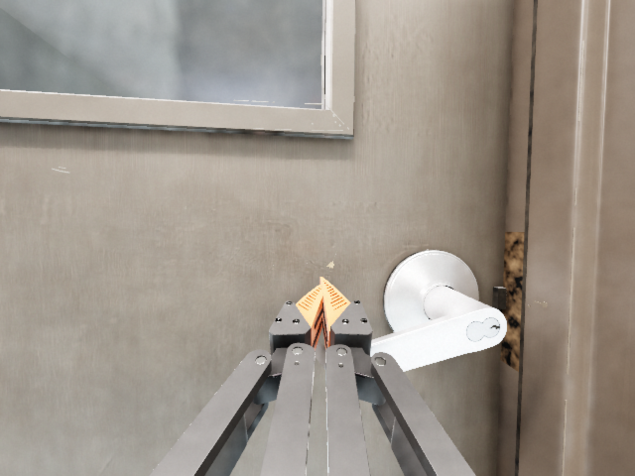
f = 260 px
Input: Now find how far the surface at (x=35, y=247) is from the surface at (x=285, y=413). Report lengths in centimeters.
Output: 23.7 cm
Input: Next: the surface at (x=285, y=413) or the surface at (x=583, y=373), which is closer to the camera?
Output: The surface at (x=285, y=413)
Input: Figure out whether the surface at (x=536, y=413) or the surface at (x=584, y=23) is nearer the camera.
Output: The surface at (x=584, y=23)
